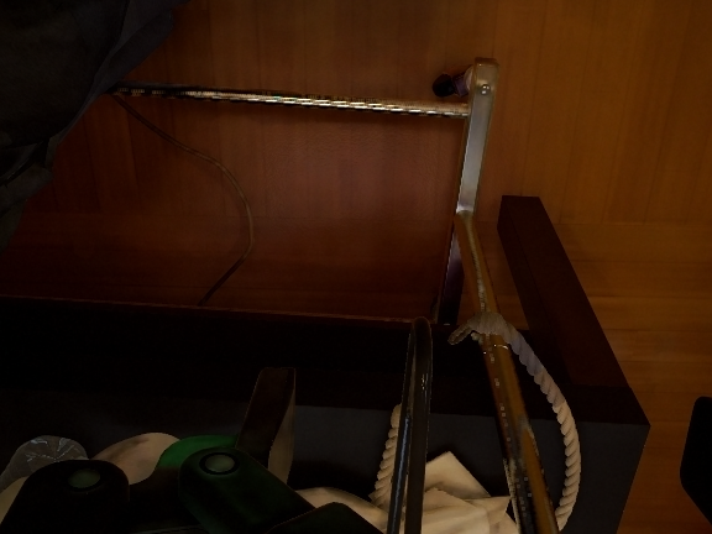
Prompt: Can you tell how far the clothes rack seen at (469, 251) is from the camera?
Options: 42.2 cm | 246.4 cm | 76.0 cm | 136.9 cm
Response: 76.0 cm

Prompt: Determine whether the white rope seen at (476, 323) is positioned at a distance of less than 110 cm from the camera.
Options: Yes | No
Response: Yes

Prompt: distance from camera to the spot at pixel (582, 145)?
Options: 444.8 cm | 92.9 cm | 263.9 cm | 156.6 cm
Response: 92.9 cm

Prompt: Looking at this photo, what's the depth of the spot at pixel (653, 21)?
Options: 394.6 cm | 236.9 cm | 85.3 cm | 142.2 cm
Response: 85.3 cm

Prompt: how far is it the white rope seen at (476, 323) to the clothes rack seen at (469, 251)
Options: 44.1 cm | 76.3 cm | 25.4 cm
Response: 25.4 cm

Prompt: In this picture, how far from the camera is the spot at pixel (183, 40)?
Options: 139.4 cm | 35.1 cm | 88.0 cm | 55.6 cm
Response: 88.0 cm

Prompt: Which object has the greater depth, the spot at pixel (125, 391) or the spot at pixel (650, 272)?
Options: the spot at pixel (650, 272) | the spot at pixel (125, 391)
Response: the spot at pixel (650, 272)

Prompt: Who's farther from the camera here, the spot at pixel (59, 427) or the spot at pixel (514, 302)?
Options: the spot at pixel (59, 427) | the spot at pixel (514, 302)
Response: the spot at pixel (514, 302)

